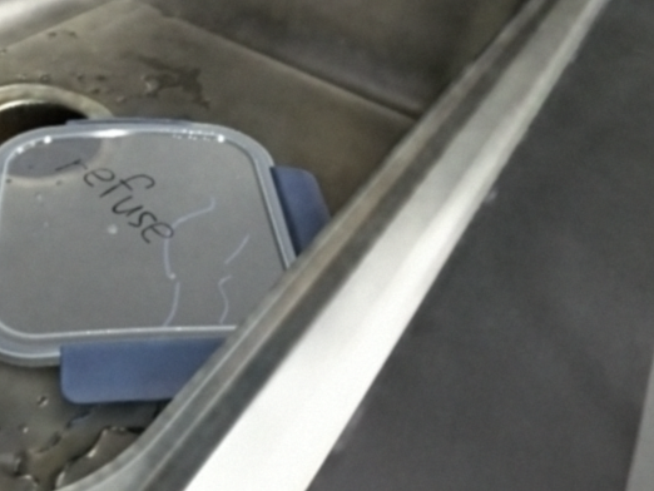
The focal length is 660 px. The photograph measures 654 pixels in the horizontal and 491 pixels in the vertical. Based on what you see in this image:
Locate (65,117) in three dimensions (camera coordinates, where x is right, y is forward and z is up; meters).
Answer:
(-0.192, 0.449, 0.094)

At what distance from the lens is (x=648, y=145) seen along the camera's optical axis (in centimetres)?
28.5

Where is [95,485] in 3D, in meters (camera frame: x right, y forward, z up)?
(-0.048, 0.130, -0.049)

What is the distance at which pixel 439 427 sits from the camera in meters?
0.163

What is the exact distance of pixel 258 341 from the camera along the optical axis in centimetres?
16.6

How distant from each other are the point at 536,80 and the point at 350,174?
0.166 metres

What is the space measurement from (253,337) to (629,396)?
95 millimetres

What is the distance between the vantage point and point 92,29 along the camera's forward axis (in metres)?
0.512

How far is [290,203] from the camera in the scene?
1.256 ft

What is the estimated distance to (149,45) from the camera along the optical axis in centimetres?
51.3

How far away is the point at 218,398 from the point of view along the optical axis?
0.151 metres

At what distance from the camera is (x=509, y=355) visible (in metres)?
0.186

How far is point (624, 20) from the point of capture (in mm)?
382

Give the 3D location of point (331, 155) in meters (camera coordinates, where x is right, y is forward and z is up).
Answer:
(-0.001, 0.458, 0.062)
